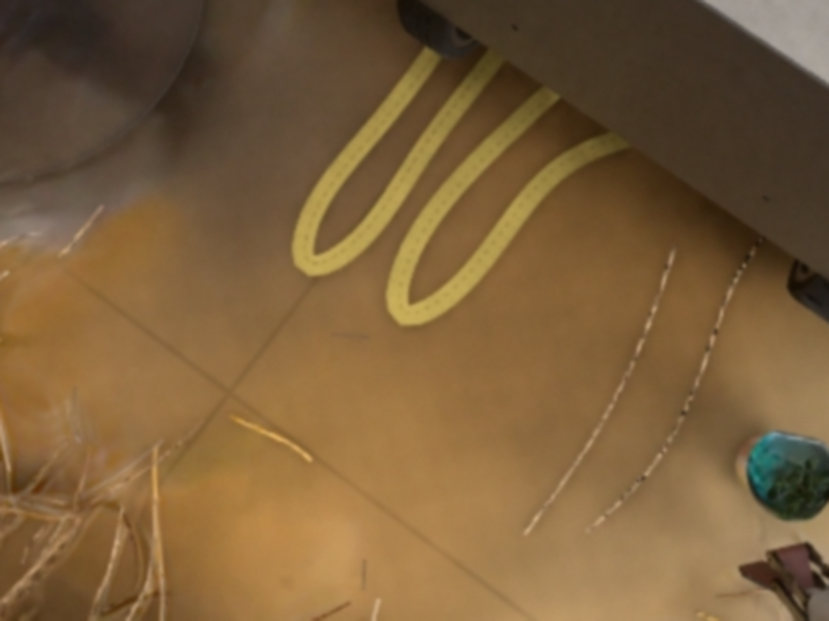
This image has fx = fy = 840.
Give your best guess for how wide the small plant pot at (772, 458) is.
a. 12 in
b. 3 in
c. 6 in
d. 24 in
b.
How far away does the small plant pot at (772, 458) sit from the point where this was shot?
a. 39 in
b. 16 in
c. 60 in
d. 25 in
d.
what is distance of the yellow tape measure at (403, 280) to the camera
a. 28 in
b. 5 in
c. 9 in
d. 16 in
a.
